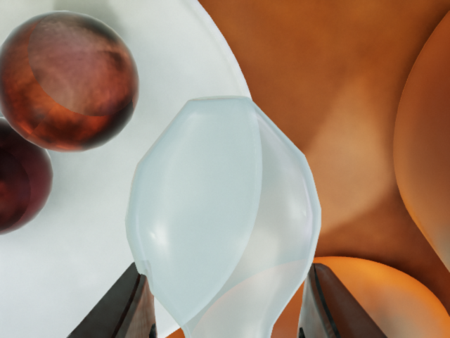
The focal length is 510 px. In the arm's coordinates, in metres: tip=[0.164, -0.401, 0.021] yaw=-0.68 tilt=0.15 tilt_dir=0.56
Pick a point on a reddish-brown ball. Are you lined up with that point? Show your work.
Reddish-brown ball: at (53, 84)
Going straight down, the gripper lands at: (213, 124)
Gap right in the picture ~ -0.047 m
Gap up in the picture ~ 0.023 m
Picture right, in the arm's axes = (cos(yaw), sin(yaw)) = (cos(-0.68), sin(-0.68)) = (0.778, -0.629)
Picture up, in the arm's axes = (-sin(yaw), cos(yaw)) = (0.629, 0.778)
Move = gap right * picture right + gap up * picture up = -0.047 * (0.778, -0.629) + 0.023 * (0.629, 0.778) = (-0.022, 0.047) m
Goal = tip + move = (0.164, -0.401) + (-0.022, 0.047) = (0.142, -0.354) m
Length of the move = sqrt((-0.022)**2 + 0.047**2) = 0.052 m
Lined up (within 0.02 m)? 0.052 >= 0.02, so no
